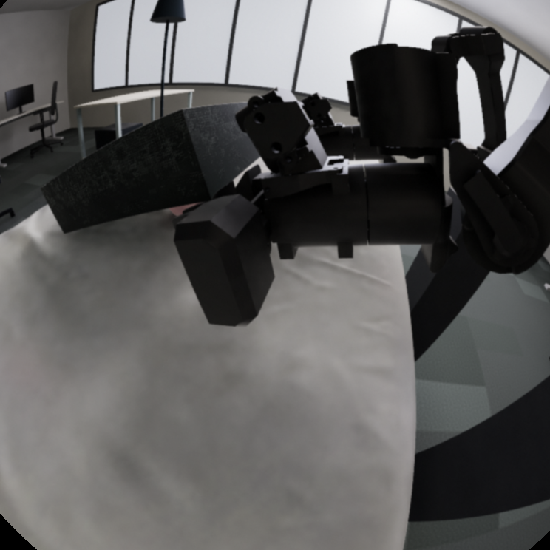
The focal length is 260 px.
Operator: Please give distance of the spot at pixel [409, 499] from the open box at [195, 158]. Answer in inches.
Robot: 11.9
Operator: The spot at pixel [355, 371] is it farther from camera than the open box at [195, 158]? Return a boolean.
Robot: True
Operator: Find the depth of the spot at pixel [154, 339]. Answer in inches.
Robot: 8.1
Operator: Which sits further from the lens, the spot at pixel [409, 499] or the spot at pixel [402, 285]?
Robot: spot at pixel [402, 285]
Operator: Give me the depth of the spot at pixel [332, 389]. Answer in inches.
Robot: 7.7
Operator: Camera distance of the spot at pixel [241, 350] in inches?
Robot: 8.4
